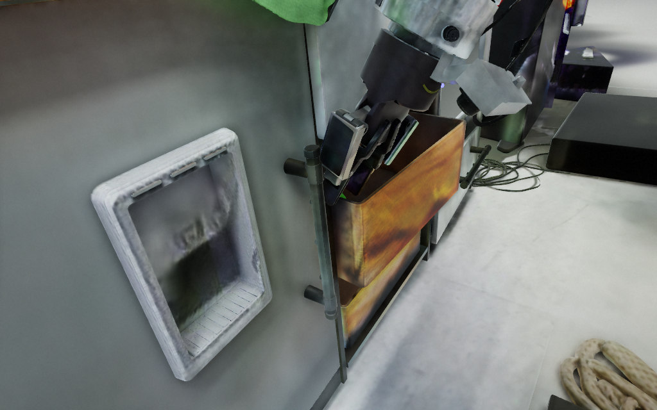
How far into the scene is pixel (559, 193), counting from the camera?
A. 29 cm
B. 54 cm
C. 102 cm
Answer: C. 102 cm
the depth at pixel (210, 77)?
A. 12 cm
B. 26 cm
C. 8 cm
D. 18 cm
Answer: B. 26 cm
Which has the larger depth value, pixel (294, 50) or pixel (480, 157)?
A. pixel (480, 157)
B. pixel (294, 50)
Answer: A. pixel (480, 157)
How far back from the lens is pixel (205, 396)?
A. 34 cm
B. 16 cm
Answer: A. 34 cm
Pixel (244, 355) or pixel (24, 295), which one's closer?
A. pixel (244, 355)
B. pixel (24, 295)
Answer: B. pixel (24, 295)
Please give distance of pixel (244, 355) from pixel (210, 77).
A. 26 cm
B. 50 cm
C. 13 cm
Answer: A. 26 cm
